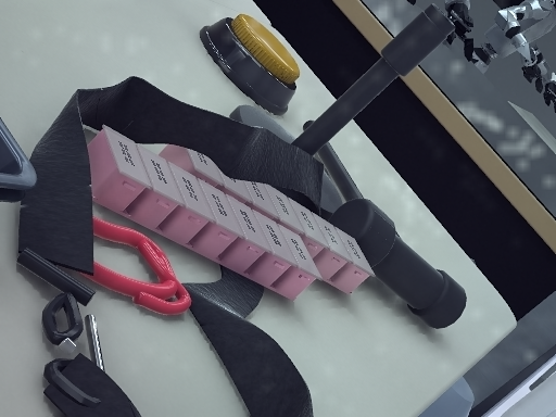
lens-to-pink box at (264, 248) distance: 46 cm
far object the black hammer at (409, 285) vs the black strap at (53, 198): the black hammer
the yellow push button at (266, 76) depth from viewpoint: 72 cm
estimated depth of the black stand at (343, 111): 64 cm
